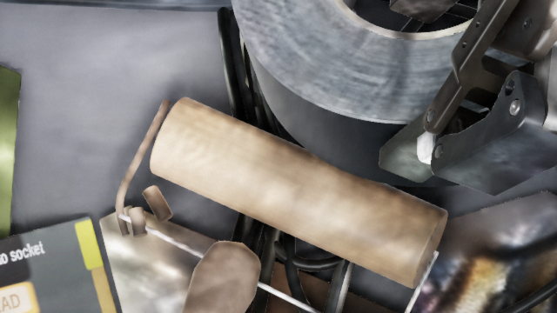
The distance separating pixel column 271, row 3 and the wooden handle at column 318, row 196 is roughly 7.8 cm.
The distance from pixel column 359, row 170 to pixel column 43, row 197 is 14.1 cm.
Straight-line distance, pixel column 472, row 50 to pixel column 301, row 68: 9.6 cm.
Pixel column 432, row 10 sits 84.9 cm from the camera.
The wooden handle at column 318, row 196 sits 86.5 cm from the camera.
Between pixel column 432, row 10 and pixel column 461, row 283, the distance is 11.4 cm.
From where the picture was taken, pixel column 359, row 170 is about 85.8 cm away.
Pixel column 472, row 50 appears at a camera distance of 75.9 cm.
